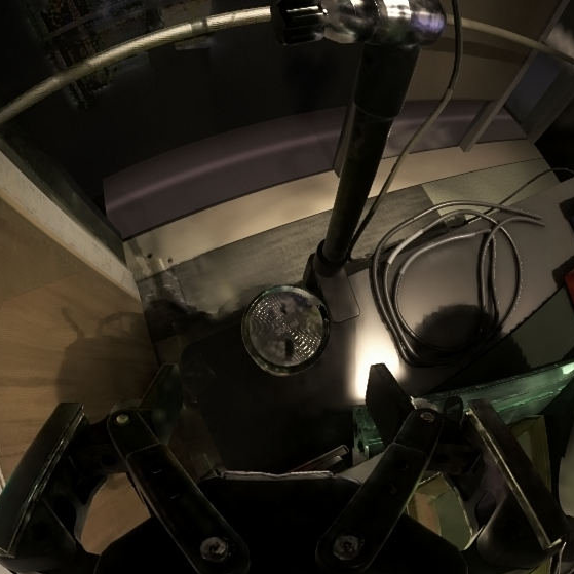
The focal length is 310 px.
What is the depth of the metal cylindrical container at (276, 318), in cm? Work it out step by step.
Real size ≈ 5.9 cm
Opposite edges: (246, 349), (326, 309)
Size in pixels = √((326 − 246)² + (349 − 309)²) = 89 px
Depth = focal length × real size / size in pixels = 310 × 5.9 / 89 = 20.6 cm
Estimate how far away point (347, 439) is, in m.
0.25
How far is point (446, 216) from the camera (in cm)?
28.5
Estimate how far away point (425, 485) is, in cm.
17.5
